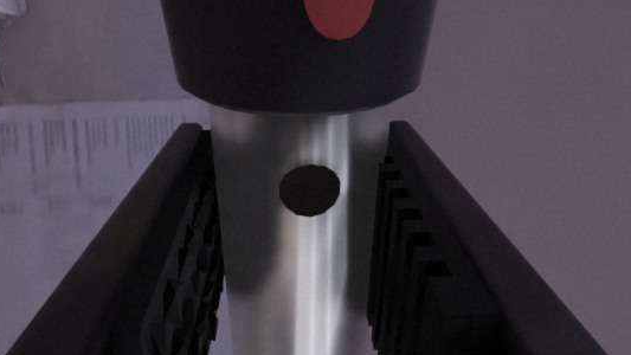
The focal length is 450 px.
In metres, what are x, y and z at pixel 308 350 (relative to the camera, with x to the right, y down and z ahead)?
(-0.001, 0.023, 0.061)

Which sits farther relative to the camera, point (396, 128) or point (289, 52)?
point (396, 128)

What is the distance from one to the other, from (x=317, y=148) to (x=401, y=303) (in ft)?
0.058

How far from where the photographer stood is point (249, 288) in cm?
5.8

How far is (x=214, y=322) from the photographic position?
56 mm

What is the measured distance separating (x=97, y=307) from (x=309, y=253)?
0.026m

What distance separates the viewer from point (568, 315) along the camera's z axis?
3.2 cm

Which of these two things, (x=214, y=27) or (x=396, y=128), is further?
(x=396, y=128)

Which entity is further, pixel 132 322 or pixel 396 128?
pixel 396 128

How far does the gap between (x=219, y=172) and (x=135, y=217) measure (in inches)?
0.53

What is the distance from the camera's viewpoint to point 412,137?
0.060 meters

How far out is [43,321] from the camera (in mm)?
31

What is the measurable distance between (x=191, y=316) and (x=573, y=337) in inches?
1.26

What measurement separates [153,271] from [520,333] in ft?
0.091

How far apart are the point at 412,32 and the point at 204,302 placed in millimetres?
37

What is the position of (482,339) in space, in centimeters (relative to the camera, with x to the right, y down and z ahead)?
(1.2, 1.1, 3.2)

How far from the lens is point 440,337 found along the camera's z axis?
3.3cm

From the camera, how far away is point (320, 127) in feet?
0.149

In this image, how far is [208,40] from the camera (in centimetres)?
3.9

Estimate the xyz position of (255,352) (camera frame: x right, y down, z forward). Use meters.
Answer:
(-0.008, 0.024, 0.063)

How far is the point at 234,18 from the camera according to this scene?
3.7 cm
